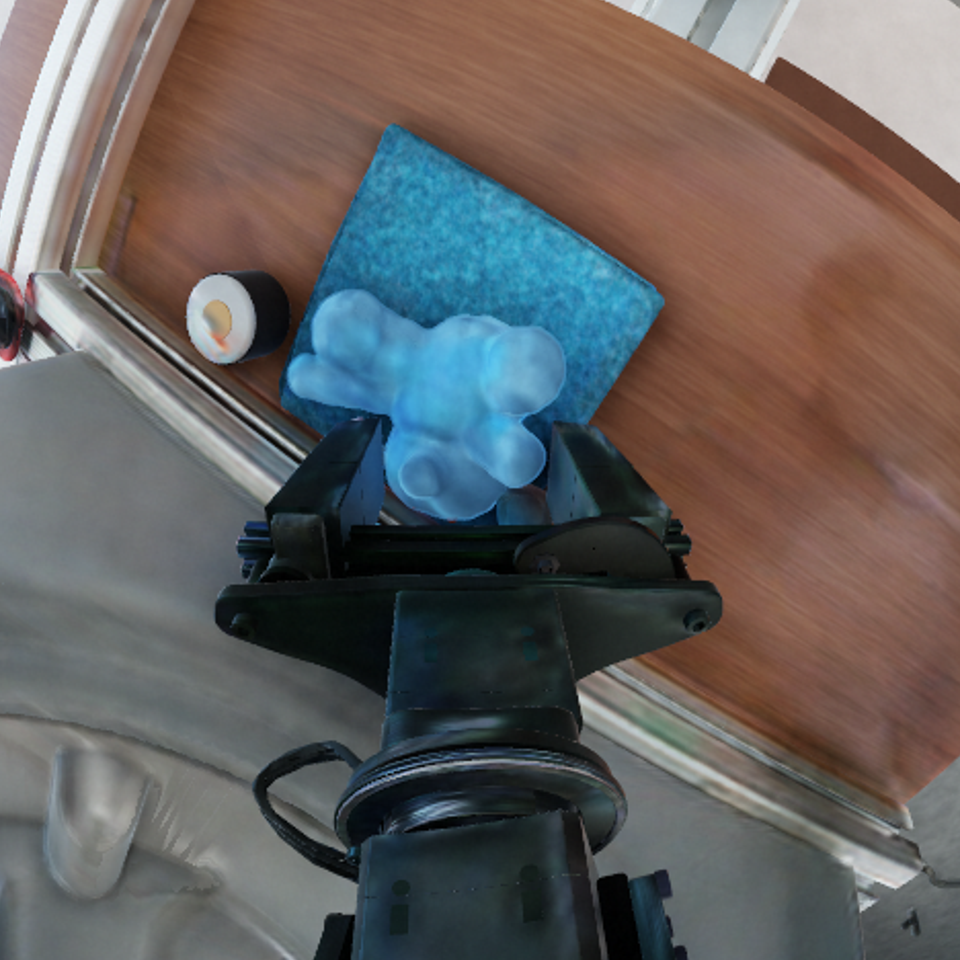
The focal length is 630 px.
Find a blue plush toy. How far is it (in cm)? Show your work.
Position in the image: (474, 398)
Edge pixels: (287, 381), (529, 431)
Apparent size = √((529 - 287)² + (431 - 381)²) = 247 px
Actual size ≈ 6.9 cm
Depth = focal length × actual size / apparent size = 630 × 6.9 / 247 = 17.6 cm
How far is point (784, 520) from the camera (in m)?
0.177
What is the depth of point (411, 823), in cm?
6.4
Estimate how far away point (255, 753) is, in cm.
14.4
